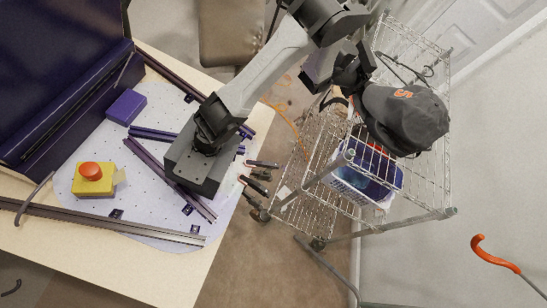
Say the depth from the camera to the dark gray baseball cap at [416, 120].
About 71.8 centimeters.

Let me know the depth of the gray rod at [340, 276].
About 137.1 centimeters.

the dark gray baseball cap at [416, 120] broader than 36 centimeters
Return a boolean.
False

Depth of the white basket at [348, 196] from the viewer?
About 102.3 centimeters.

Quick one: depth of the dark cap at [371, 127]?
About 79.7 centimeters.

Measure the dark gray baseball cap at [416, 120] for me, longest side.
About 25.6 centimeters.

